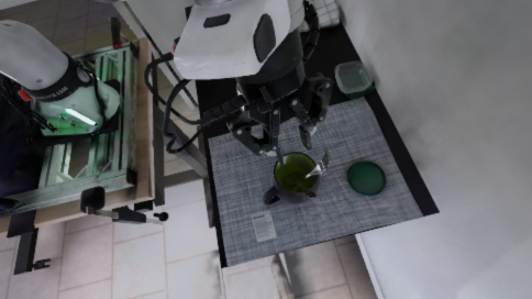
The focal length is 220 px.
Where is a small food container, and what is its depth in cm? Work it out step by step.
Position in the image: (359, 78)
Edges: (336, 80), (370, 73)
Span in pixels = sqrt((370 - 336)^2 + (80 - 73)^2) = 35 px
Real span: about 9.7 cm
Depth = focal length * real span / span in pixels = 220 * 9.7 / 35 = 61.0 cm
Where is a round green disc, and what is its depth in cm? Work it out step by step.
Position in the image: (369, 177)
Edges: (347, 178), (385, 178)
Span in pixels = 385 - 347 = 38 px
Real span: about 8.8 cm
Depth = focal length * real span / span in pixels = 220 * 8.8 / 38 = 50.9 cm
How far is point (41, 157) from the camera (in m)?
0.611
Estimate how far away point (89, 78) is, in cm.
55.3
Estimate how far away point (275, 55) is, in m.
0.192
